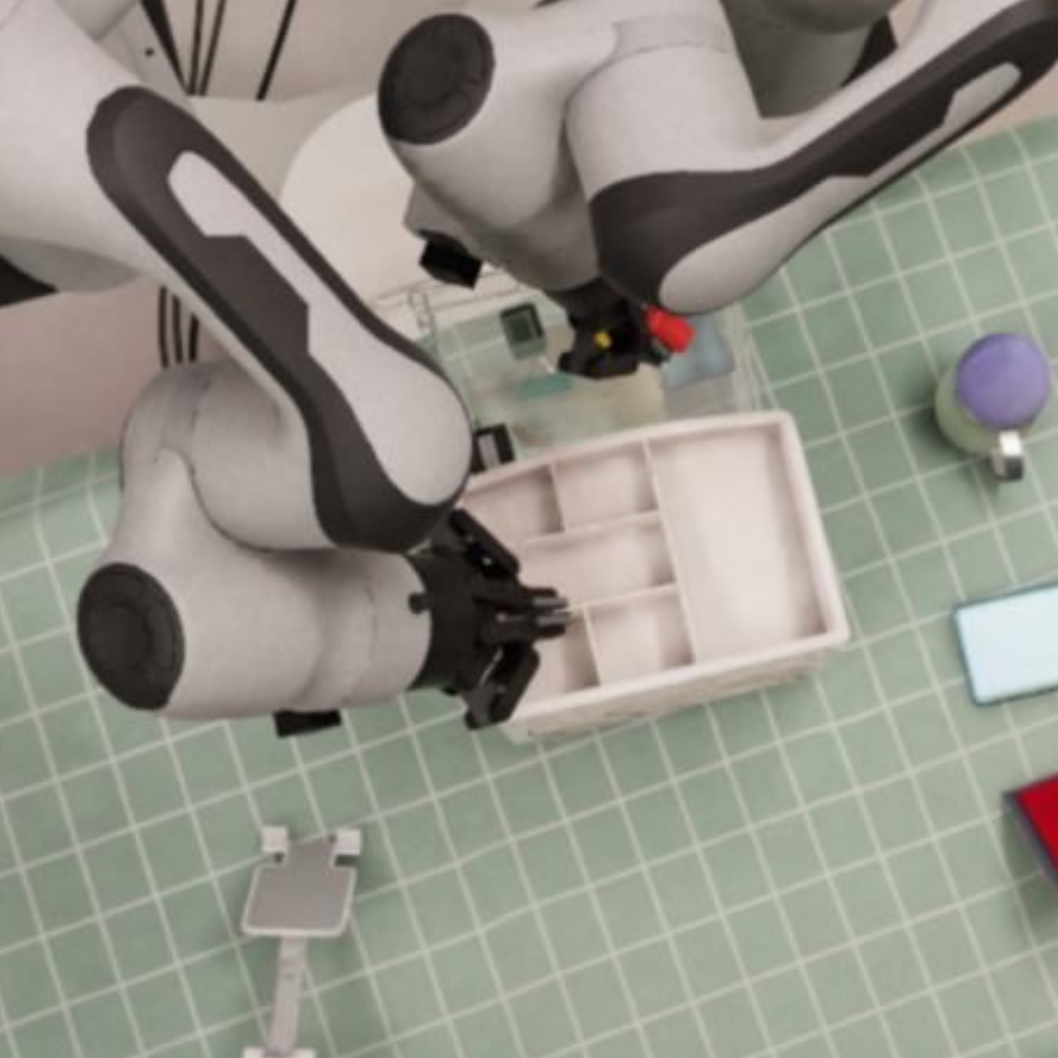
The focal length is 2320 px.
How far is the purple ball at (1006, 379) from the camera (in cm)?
153.9
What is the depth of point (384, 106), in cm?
114.9
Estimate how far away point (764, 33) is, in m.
1.549
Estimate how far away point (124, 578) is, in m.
1.082
